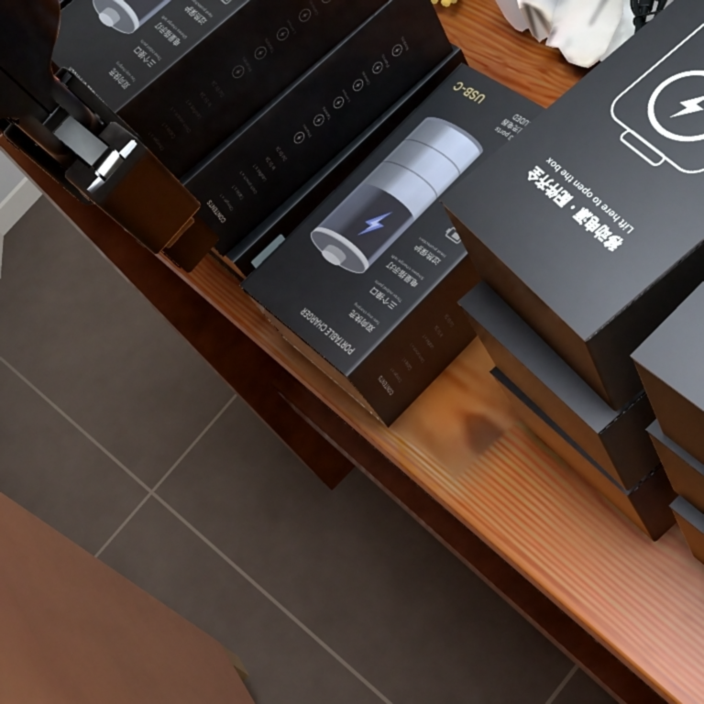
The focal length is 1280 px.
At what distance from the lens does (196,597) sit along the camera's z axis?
5.116 feet

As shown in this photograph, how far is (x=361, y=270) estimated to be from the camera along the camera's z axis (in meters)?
0.685

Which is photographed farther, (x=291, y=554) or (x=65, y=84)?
(x=291, y=554)

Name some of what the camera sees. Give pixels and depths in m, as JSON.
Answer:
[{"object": "black box", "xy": [315, 126], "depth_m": 0.713}]

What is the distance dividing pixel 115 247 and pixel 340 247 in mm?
500

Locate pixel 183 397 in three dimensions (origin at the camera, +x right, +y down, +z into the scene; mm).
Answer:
(-228, 61, 1727)

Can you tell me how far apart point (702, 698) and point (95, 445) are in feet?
4.203

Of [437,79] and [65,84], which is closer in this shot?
[65,84]

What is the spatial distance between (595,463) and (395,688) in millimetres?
885

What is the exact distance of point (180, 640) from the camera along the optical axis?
1307 mm

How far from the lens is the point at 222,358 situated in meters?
1.316

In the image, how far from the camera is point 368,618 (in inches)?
57.33

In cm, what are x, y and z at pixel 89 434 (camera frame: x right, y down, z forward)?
(-36.2, 11.4, 175.8)

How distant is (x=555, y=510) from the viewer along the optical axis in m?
0.639

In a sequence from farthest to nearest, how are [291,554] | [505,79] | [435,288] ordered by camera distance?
[291,554]
[505,79]
[435,288]

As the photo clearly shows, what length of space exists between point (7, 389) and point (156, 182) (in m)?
1.463

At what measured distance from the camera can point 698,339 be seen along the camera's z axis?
45.1 cm

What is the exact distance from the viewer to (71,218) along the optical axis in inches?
43.53
